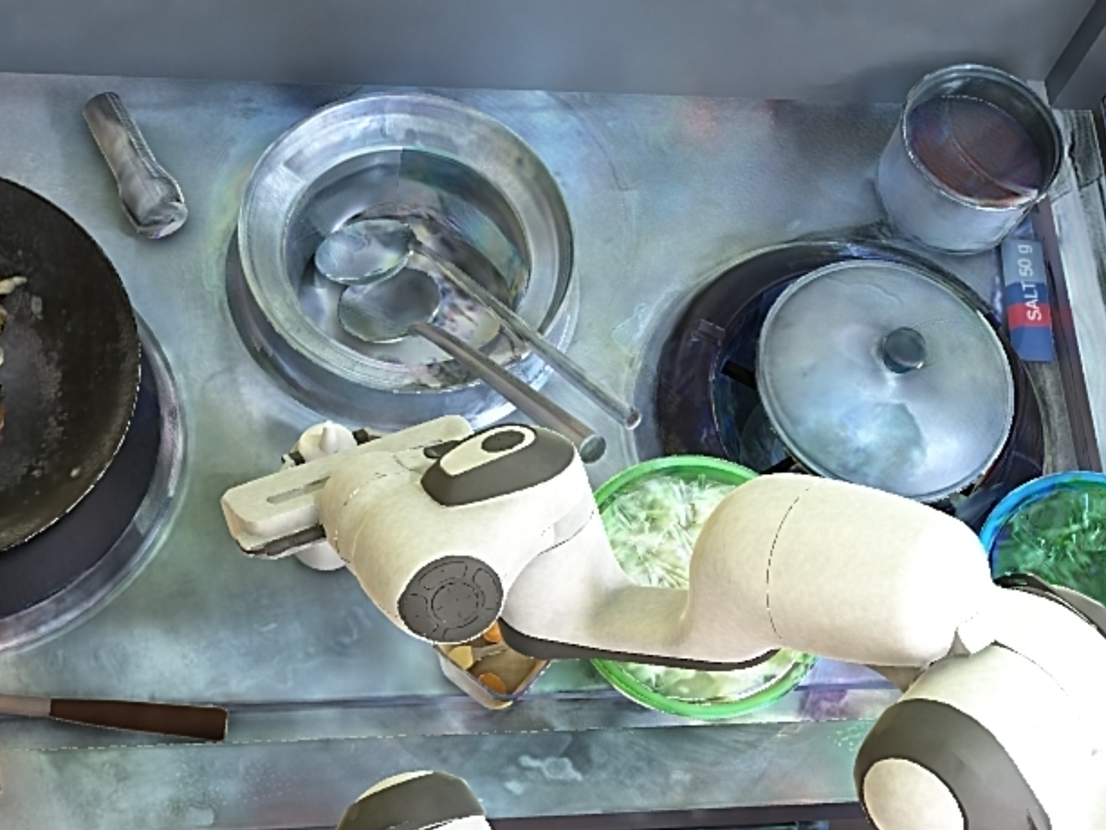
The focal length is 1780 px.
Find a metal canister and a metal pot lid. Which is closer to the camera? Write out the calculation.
Metal canister: at (942, 184), depth ≈ 178.7 cm
Metal pot lid: at (841, 356), depth ≈ 161.2 cm
Depths: 161.2 < 178.7
Closer to the camera: metal pot lid
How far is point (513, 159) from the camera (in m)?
1.694
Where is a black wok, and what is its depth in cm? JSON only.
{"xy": [78, 334], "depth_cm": 154.2}
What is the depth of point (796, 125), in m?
1.851
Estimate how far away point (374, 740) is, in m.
1.500
